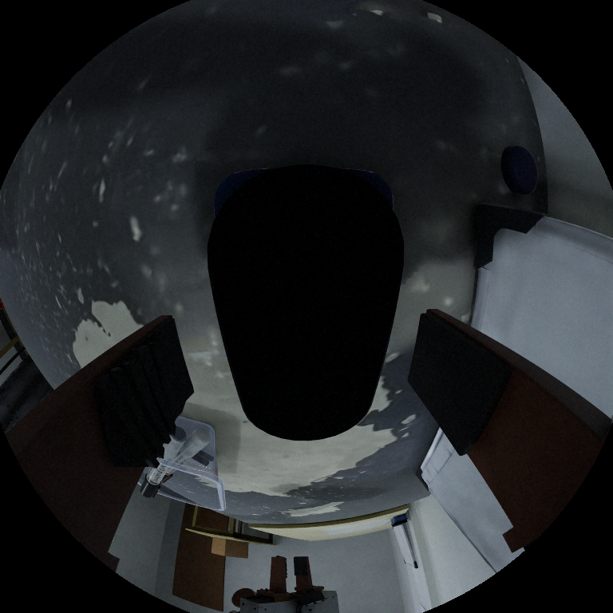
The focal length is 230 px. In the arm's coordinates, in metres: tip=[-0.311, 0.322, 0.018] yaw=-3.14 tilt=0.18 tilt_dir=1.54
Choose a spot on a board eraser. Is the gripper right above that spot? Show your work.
Board eraser: pixel (315, 313)
Going straight down, the gripper lands at: (301, 342)
Error right in the image ≈ 0.004 m
Error up in the image ≈ 0.010 m
Image right, in the arm's axes = (cos(yaw), sin(yaw)) = (cos(-3.14), sin(-3.14)) = (-1.000, -0.002)
Image up, in the arm's axes = (-sin(yaw), cos(yaw)) = (0.002, -1.000)
Move = error right * image right + error up * image up = 0.004 * (-1.000, -0.002) + 0.010 * (0.002, -1.000) = (-0.004, -0.010) m
Goal = tip + move = (-0.311, 0.322) + (-0.004, -0.010) = (-0.315, 0.312) m
Distance to move = sqrt((-0.004)^2 + (-0.010)^2) = 0.011 m
Lined up (within 0.02 m)? 0.011 < 0.02, so yes
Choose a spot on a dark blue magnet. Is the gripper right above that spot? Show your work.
Dark blue magnet: pixel (521, 168)
Going straight down, the gripper lands at: (301, 342)
Error right in the image ≈ 0.132 m
Error up in the image ≈ 0.085 m
Image right, in the arm's axes = (cos(yaw), sin(yaw)) = (cos(-3.14), sin(-3.14)) = (-1.000, -0.002)
Image up, in the arm's axes = (-sin(yaw), cos(yaw)) = (0.002, -1.000)
Move = error right * image right + error up * image up = 0.132 * (-1.000, -0.002) + 0.085 * (0.002, -1.000) = (-0.132, -0.085) m
Goal = tip + move = (-0.311, 0.322) + (-0.132, -0.085) = (-0.443, 0.237) m
Distance to move = sqrt((-0.132)^2 + (-0.085)^2) = 0.157 m
Lined up (within 0.02 m)? 0.157 >= 0.02, so no
